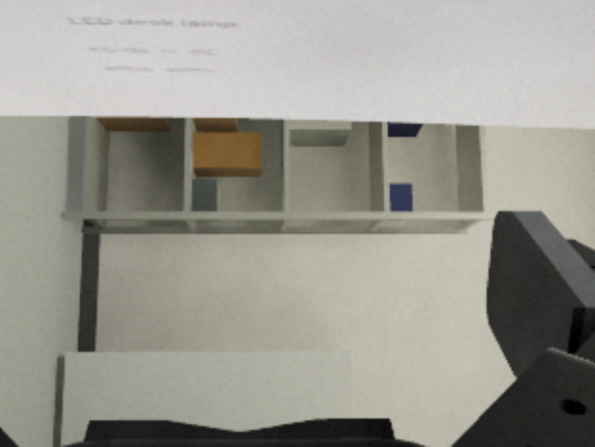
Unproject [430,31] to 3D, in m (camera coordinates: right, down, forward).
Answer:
(0.022, -0.032, 0.143)

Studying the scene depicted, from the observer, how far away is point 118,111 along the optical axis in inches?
7.91

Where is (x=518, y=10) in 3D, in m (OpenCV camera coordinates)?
(0.035, -0.033, 0.133)

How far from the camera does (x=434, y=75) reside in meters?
0.169

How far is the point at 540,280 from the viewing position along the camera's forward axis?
12.5 centimetres

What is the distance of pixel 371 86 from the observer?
17.8cm

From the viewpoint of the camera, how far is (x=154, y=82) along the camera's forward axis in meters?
0.177

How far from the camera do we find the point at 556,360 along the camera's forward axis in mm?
89

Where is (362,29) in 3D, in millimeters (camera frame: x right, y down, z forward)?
(11, -33, 143)

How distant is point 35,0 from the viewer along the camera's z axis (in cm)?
13.1

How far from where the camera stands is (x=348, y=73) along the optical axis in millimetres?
168

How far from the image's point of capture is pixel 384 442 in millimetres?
86
